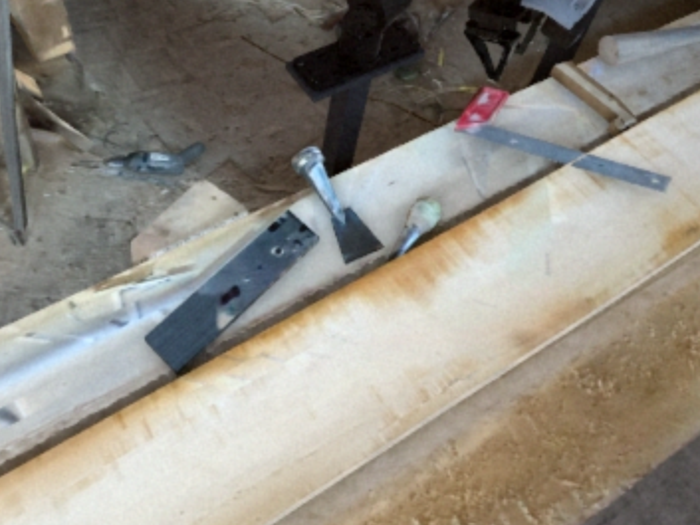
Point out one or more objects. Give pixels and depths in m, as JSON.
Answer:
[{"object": "dark plate", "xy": [248, 266], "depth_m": 0.991}, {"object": "wide chisel", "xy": [351, 250], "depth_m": 1.037}, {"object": "red handled try square", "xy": [486, 104], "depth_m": 1.219}, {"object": "pale plank", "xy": [225, 426], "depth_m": 0.827}, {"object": "wooden batten", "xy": [599, 104], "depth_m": 1.232}]

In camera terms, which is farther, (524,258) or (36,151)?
(36,151)

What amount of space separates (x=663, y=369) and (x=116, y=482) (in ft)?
2.296

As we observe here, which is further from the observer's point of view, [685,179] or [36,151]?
[36,151]

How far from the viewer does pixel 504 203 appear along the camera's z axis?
1.051 m

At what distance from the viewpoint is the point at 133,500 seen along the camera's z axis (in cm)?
77.1

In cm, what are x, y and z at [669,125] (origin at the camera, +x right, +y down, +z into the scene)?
(48.2, -20.7, 117.7)

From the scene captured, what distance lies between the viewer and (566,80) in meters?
1.260

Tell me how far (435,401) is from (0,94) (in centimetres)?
127.7

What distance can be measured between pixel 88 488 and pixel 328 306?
0.344 metres

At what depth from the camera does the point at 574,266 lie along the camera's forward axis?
3.317ft

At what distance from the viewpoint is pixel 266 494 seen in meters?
0.795

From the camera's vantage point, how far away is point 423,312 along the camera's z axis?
941 millimetres

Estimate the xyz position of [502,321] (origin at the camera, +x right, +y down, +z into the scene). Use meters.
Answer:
(0.189, 0.074, 0.950)

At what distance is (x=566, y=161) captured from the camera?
111.1 centimetres

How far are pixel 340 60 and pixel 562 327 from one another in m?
0.516

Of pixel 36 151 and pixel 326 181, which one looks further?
pixel 36 151

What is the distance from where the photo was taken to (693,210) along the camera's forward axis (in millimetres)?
1093
